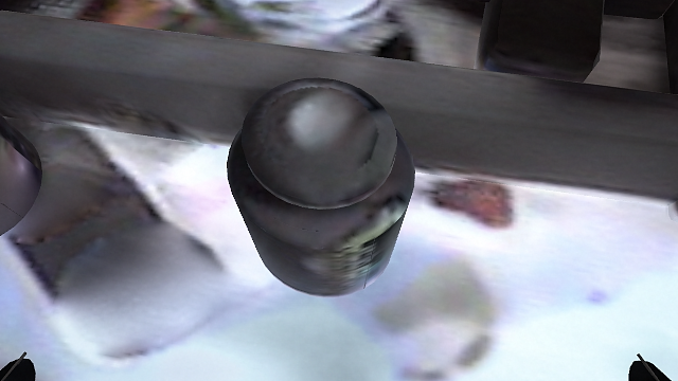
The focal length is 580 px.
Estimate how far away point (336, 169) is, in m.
0.136
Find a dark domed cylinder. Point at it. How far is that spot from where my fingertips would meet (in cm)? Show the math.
Where the fingertips would meet: pixel (329, 311), depth ≈ 10.9 cm
Dark domed cylinder: pixel (357, 175), depth ≈ 13.6 cm
Forward = object depth − fingertip depth = 13.6 − 10.9 = 2.7 cm
Right of the fingertips ≈ 0.6 cm
Down from the fingertips ≈ -2.7 cm
Distance = √(forward² + right² + down²) = √(2.7² + 0.6² + (-2.7)²) = 3.9 cm
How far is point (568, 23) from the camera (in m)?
0.201
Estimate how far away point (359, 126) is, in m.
0.140
